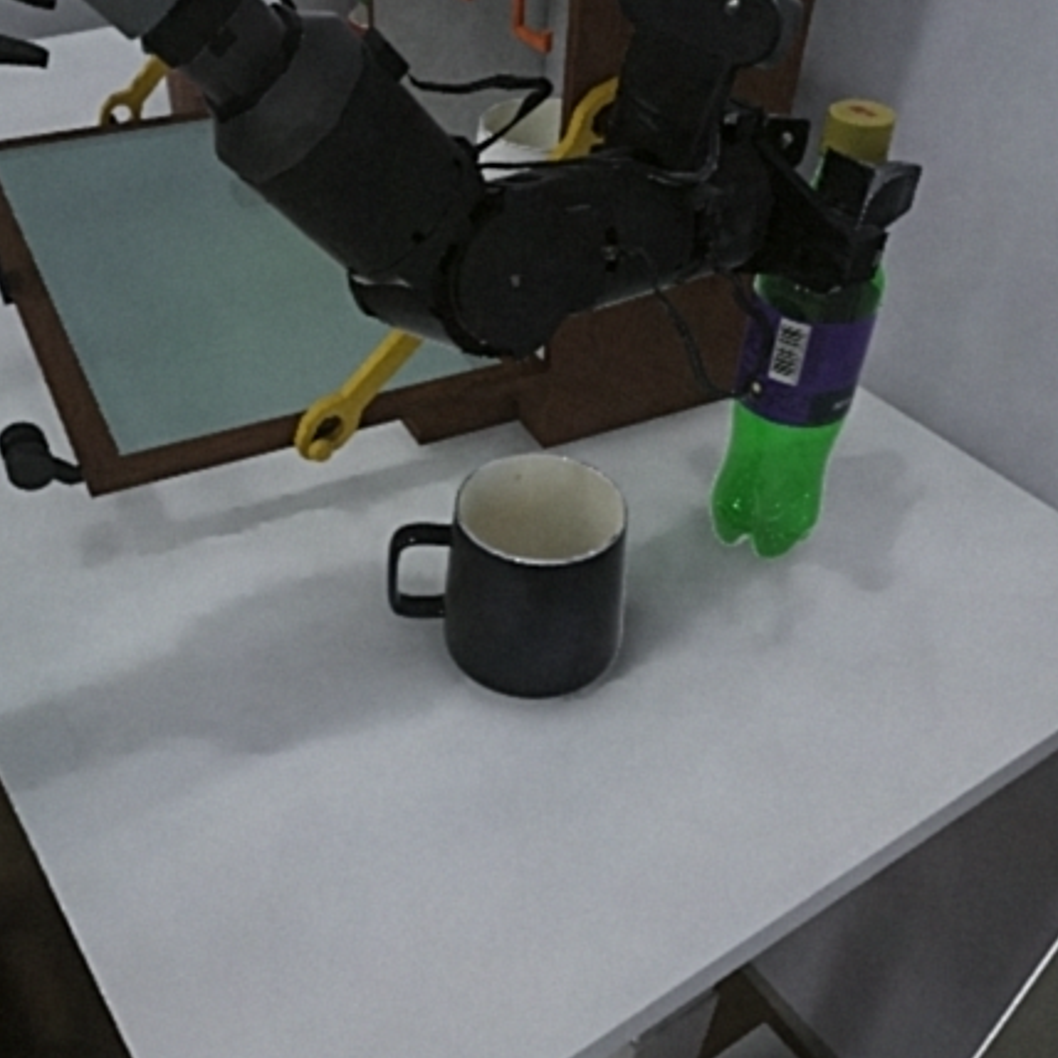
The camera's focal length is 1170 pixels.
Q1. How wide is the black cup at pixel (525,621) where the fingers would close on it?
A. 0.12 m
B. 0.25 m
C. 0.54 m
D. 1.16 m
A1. A. 0.12 m

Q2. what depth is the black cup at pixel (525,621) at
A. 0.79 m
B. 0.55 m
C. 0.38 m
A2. B. 0.55 m

